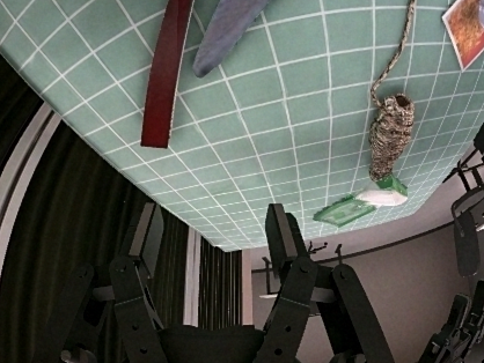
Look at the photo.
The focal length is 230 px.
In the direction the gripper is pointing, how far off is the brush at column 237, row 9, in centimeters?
7.7 cm
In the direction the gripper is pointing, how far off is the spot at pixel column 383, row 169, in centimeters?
11.5 cm
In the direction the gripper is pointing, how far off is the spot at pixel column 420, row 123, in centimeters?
11.7 cm
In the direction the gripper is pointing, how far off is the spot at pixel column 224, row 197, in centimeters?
18.2 cm
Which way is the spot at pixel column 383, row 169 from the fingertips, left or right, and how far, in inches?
right 9.0 in
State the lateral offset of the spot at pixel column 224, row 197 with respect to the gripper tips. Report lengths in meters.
right 0.012 m
